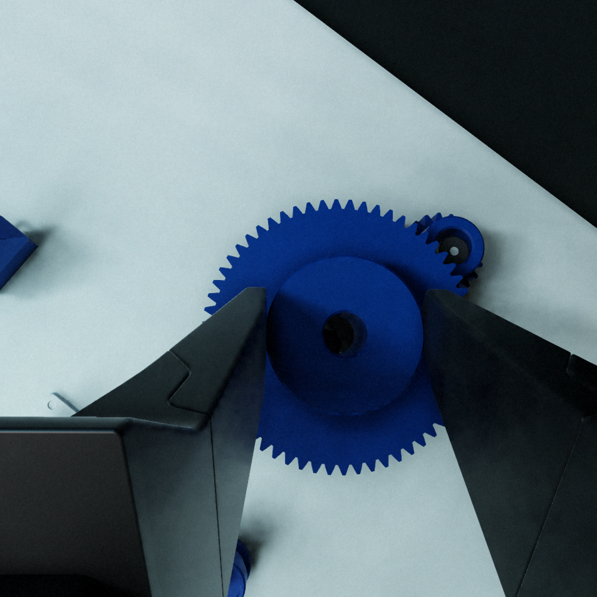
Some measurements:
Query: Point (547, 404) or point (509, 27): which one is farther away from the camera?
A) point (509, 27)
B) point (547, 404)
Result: A
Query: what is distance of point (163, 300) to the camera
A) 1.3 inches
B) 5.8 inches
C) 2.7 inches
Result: B
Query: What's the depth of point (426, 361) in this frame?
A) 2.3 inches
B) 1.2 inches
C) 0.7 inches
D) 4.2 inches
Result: D
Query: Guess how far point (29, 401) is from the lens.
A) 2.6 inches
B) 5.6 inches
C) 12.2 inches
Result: B
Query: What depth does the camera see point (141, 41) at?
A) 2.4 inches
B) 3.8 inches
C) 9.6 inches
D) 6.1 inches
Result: D
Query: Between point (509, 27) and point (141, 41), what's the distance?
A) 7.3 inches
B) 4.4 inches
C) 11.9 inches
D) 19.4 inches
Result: B
